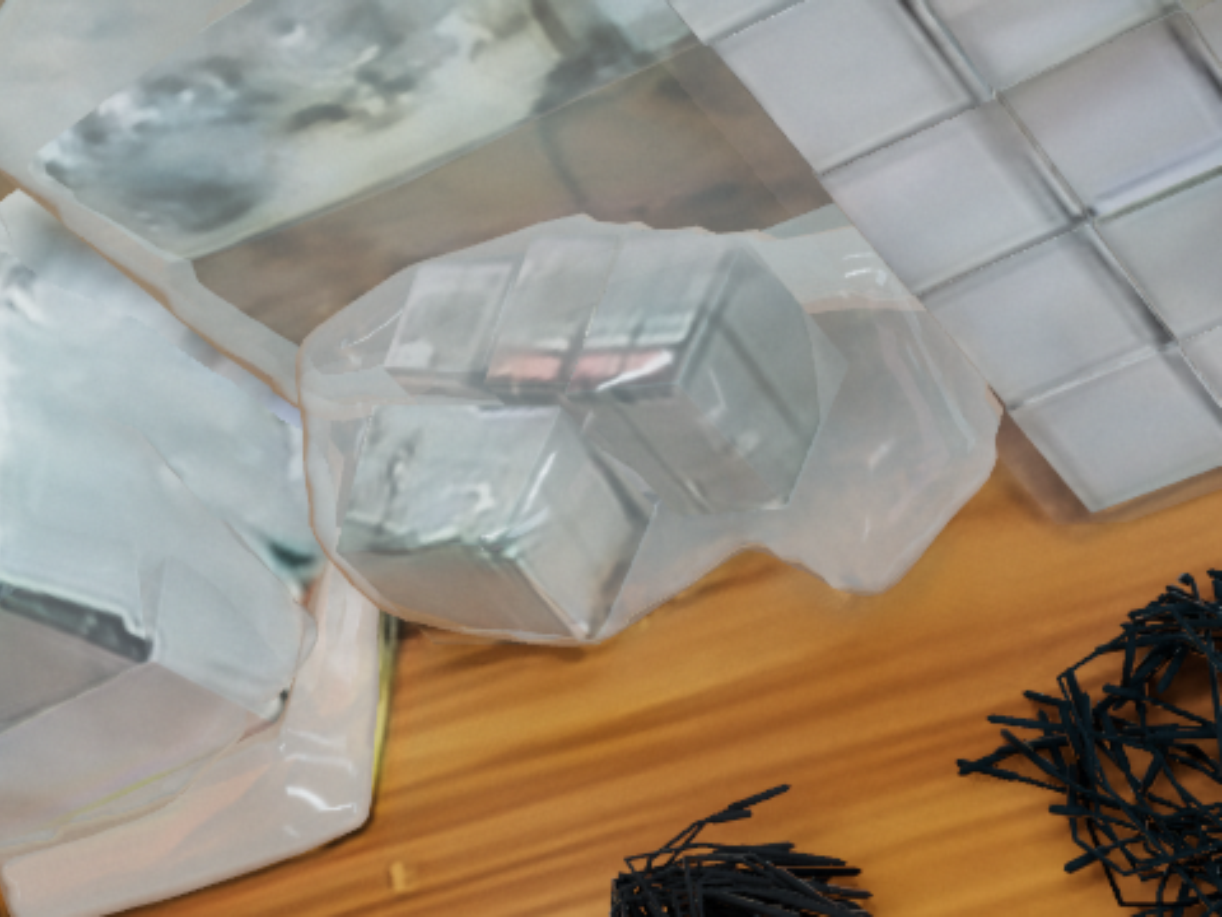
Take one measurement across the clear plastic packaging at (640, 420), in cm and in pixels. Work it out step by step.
Actual size ≈ 8.6 cm
Edges: (610, 249), (671, 598)
Size in pixels = √((671 − 610)² + (598 − 249)²) = 354 px
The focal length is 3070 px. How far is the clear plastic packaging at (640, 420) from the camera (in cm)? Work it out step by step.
Distance from the camera = focal length × actual size / size in pixels = 3070 × 8.6 / 354 = 74.6 cm
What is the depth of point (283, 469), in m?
0.803
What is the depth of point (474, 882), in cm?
74.4
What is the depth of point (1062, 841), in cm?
65.0
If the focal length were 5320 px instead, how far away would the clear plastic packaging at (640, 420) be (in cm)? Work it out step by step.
Distance from the camera = focal length × actual size / size in pixels = 5320 × 8.6 / 354 = 129.2 cm
